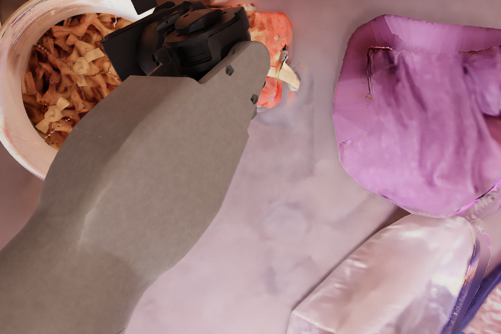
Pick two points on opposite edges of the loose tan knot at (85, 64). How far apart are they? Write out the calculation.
True size ≈ 6.6 cm
Opposite edges: (76, 82), (95, 48)
Apparent size = √((95 − 76)² + (82 − 48)²) = 39 px
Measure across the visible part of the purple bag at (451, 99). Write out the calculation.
True size ≈ 46.4 cm
Opposite edges: (436, 217), (462, 24)
Apparent size = √((462 − 436)² + (217 − 24)²) = 195 px
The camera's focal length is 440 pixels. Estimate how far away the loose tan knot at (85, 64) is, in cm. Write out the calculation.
Distance from the camera = focal length × true size / apparent size = 440 × 6.6 / 39 = 74.5 cm
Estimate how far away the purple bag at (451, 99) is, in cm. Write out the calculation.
Distance from the camera = focal length × true size / apparent size = 440 × 46.4 / 195 = 104.7 cm
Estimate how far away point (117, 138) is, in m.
0.27
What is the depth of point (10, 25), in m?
0.59
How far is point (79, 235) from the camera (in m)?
0.26
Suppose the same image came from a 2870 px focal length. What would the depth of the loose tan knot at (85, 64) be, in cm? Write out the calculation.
Distance from the camera = focal length × true size / apparent size = 2870 × 6.6 / 39 = 485.7 cm
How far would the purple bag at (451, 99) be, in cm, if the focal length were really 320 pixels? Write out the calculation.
Distance from the camera = focal length × true size / apparent size = 320 × 46.4 / 195 = 76.1 cm
